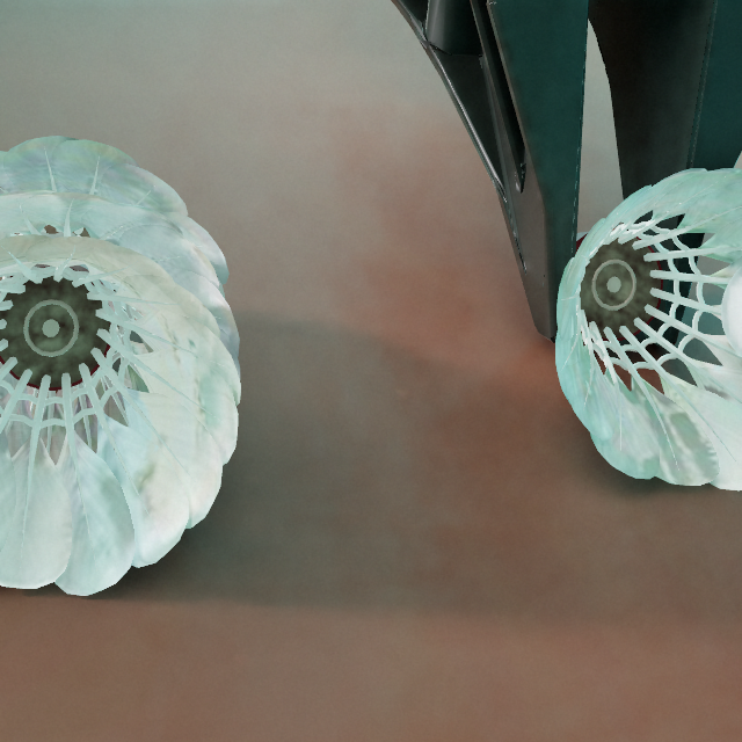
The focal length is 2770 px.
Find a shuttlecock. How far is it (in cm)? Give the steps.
Position in the image: (609, 262)
Edge pixels: (648, 185), (648, 478)
Apparent size = 478 − 185 = 293 px
Physical size ≈ 5.7 cm
Distance = focal length × physical size / apparent size = 2770 × 5.7 / 293 = 53.9 cm
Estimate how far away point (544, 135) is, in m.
0.57
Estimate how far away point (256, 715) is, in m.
0.45
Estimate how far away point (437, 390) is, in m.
0.56
